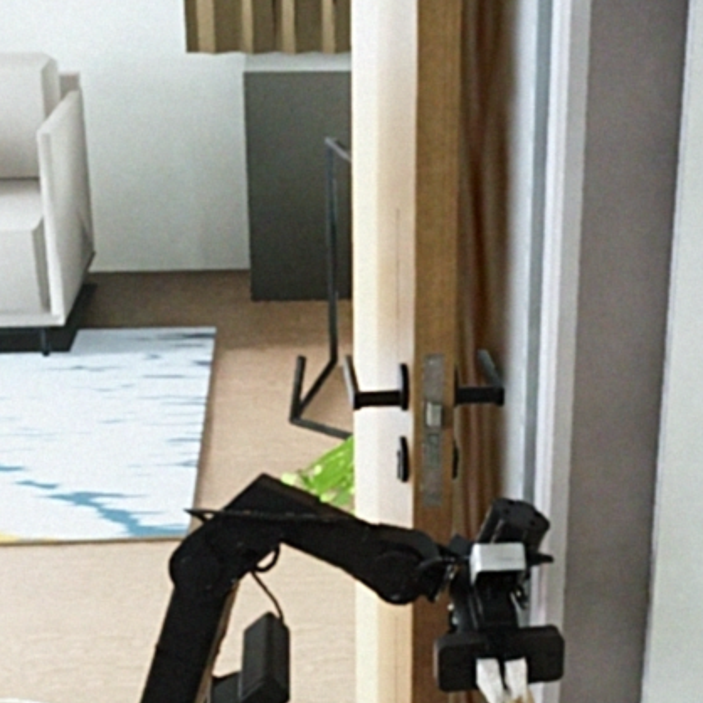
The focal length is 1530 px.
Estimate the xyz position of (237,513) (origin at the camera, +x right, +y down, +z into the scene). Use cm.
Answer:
(-10.3, 14.8, 139.7)

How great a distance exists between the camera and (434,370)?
153.3cm

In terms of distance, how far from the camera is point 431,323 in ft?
4.980

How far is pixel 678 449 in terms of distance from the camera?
1.423m

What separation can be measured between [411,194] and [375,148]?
0.393 metres

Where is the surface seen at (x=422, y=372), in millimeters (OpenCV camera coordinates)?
(72, 21, 1533)

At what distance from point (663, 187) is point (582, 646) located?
46.4cm

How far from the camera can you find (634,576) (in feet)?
4.865

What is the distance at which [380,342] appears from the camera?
74.51 inches

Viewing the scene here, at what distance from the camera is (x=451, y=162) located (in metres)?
1.469

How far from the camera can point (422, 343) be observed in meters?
1.524

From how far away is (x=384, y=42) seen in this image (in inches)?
68.52

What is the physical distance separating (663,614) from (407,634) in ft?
1.009

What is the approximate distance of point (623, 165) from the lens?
4.440 feet

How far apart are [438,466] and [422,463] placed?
0.053 feet

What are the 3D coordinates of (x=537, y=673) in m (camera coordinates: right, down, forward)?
(0.161, 0.279, 1.313)

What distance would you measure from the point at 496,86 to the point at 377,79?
0.256 m
